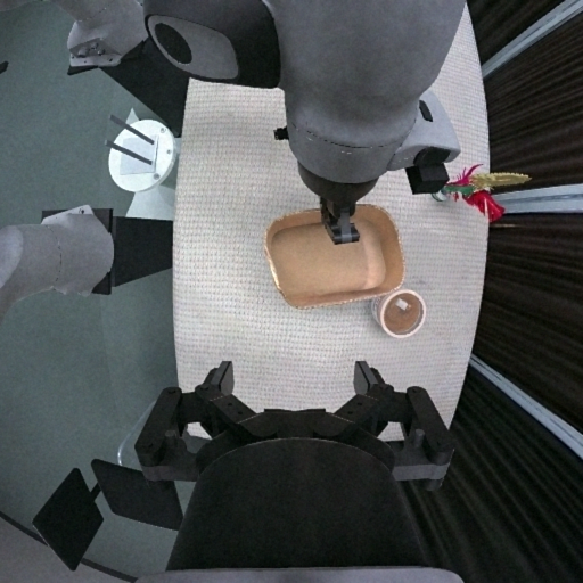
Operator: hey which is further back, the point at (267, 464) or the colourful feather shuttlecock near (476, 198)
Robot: colourful feather shuttlecock near (476, 198)
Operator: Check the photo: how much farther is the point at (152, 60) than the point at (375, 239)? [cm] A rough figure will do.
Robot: 7
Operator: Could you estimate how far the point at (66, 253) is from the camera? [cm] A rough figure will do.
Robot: 38
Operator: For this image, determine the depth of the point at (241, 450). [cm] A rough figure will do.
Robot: 8
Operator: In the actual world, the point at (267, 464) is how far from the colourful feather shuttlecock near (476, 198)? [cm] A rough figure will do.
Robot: 45
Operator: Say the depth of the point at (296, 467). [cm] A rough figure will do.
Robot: 7
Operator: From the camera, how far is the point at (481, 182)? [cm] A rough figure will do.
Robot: 38
